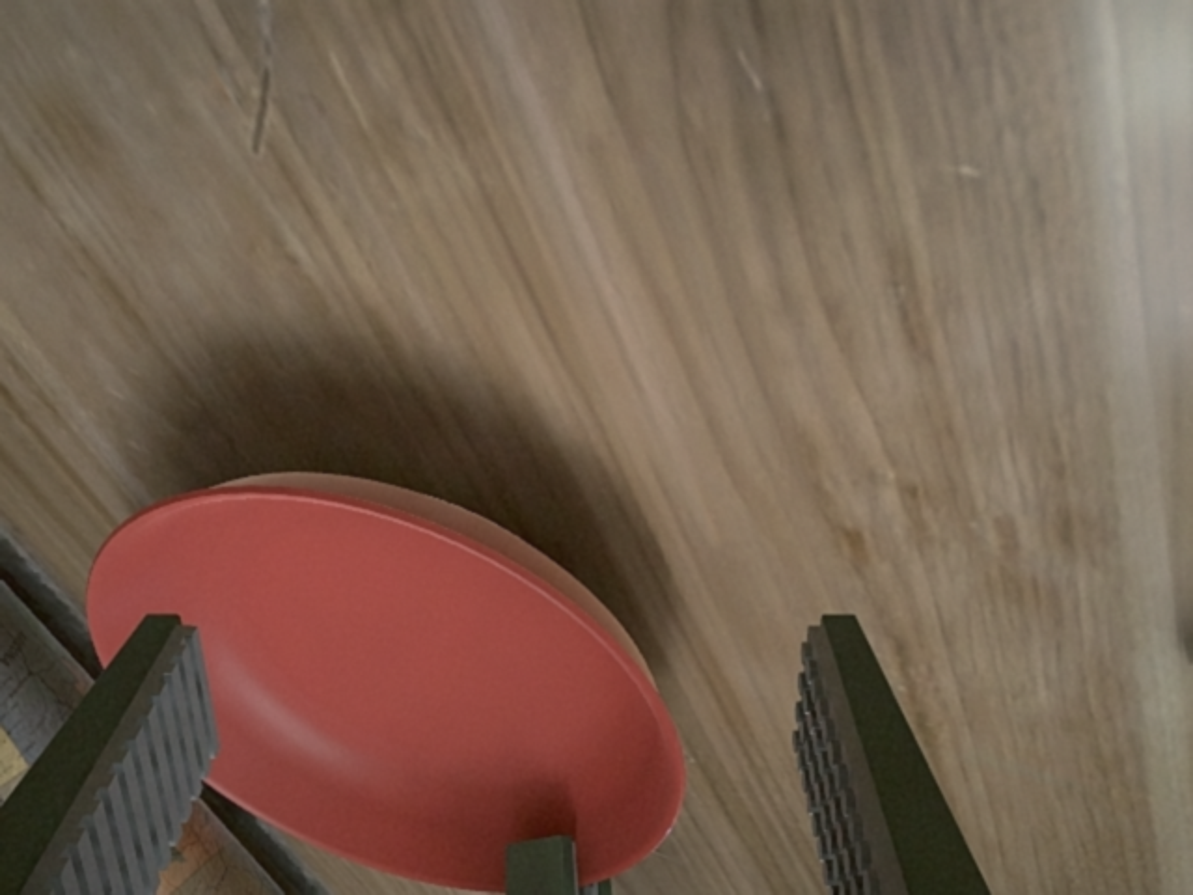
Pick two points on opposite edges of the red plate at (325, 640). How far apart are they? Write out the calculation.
Physical size ≈ 16.8 cm
Opposite edges: (98, 548), (681, 807)
Size in the image = sqrt((681 - 98)^2 + (807 - 548)^2) = 638 px
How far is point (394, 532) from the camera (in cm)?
29.7
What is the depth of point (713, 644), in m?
0.33
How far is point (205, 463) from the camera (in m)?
0.33
